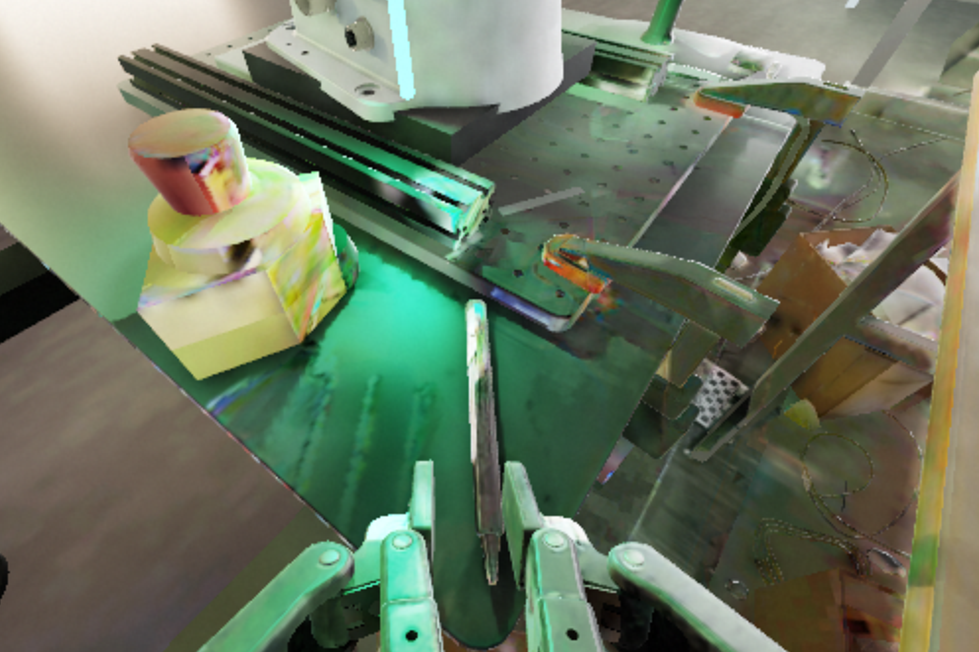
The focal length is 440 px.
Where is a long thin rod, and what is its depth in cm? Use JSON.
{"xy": [491, 519], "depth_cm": 16.2}
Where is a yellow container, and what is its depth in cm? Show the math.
Position in the image: (280, 264)
Edge pixels: (150, 258), (324, 195)
Span in the image = sqrt((324 - 150)**2 + (258 - 195)**2) = 185 px
True span ~ 8.2 cm
Depth = focal length * true span / span in the image = 440 * 8.2 / 185 = 19.5 cm
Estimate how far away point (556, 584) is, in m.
0.102
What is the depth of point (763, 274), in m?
1.488
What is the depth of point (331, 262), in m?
0.225
